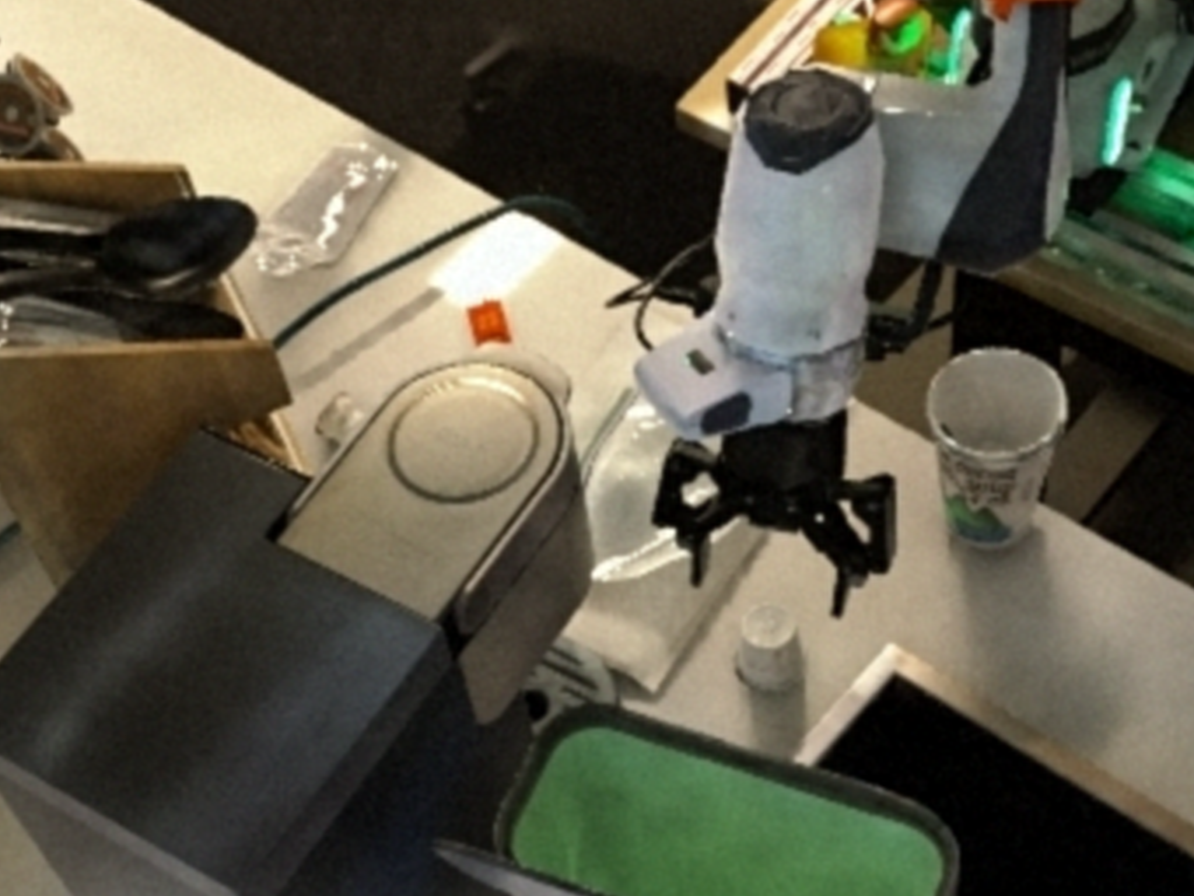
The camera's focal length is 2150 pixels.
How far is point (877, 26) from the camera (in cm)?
176.5
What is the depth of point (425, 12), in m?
3.074
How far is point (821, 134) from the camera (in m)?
1.116
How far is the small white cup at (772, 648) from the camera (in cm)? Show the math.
Physical span ≈ 5.9 cm
Opposite edges: (772, 606), (772, 692)
Apparent span = 692 - 606 = 86 px
Distance = focal length * physical span / apparent span = 2150 * 5.9 / 86 = 147.5 cm
